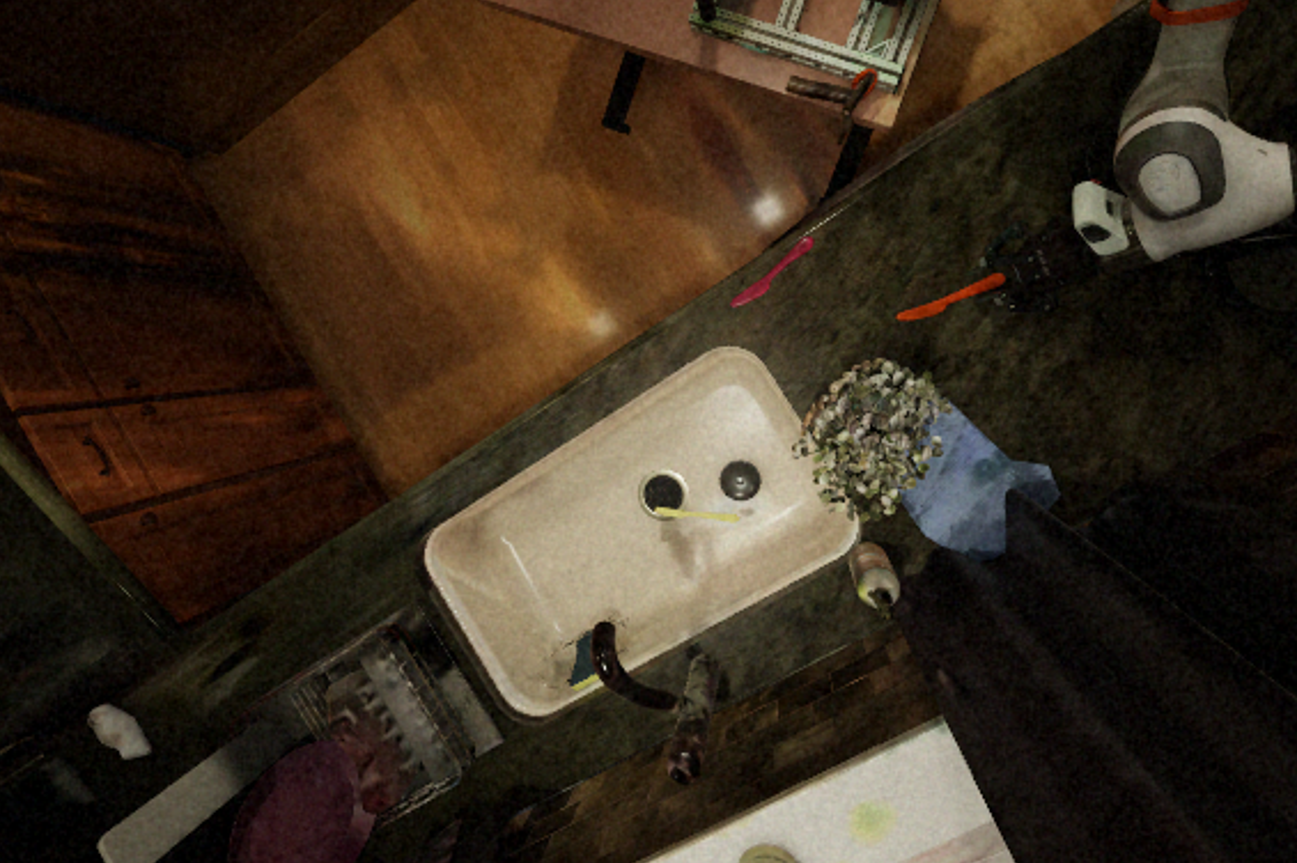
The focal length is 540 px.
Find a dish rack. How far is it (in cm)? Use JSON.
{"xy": [379, 724], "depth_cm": 95.0}
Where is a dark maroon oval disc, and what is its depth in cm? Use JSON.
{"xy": [278, 815], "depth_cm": 86.1}
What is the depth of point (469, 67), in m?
1.881
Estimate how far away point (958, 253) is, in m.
0.854
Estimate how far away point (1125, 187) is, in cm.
59.7
